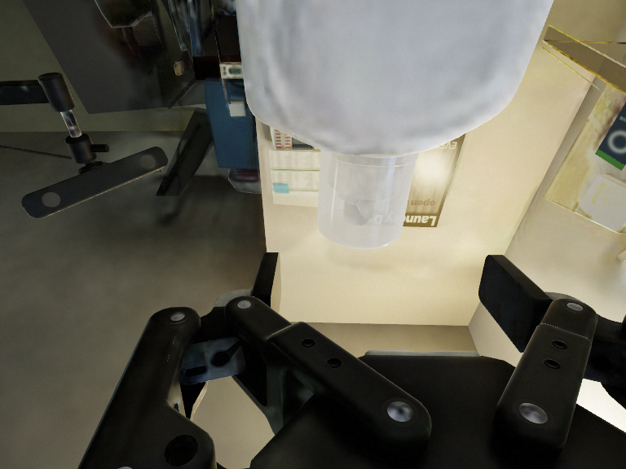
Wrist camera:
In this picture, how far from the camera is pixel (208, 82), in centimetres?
The camera is 122.5 cm from pixel (208, 82).
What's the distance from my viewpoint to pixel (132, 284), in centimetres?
The camera is 187.0 cm from pixel (132, 284).
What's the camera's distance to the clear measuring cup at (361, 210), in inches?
I'd estimate 9.2 in.
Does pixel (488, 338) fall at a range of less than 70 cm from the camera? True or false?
False
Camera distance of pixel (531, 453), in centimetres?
Roughly 6.7 cm from the viewpoint.
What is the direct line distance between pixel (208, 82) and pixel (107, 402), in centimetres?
~124.0 cm
